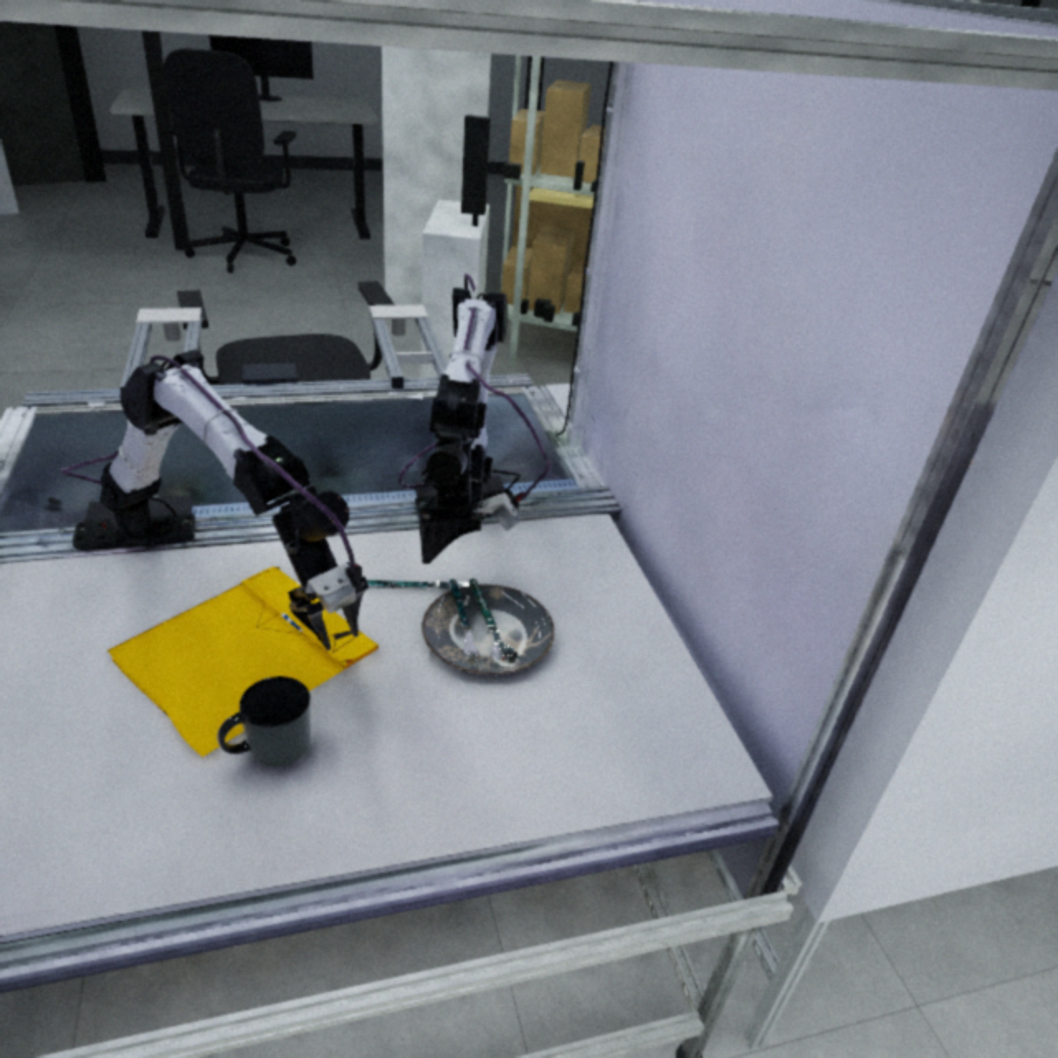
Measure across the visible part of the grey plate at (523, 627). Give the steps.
True span: about 21.6 cm
Edge pixels: (421, 629), (553, 629)
Apparent span = 553 - 421 = 132 px
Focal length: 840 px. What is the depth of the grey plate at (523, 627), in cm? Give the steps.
Depth = focal length * true span / apparent span = 840 * 21.6 / 132 = 137.5 cm
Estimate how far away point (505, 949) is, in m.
1.73
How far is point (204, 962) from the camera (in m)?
1.66
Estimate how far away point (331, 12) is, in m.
0.45
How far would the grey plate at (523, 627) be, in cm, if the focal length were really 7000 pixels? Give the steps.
Depth = focal length * true span / apparent span = 7000 * 21.6 / 132 = 1145.5 cm
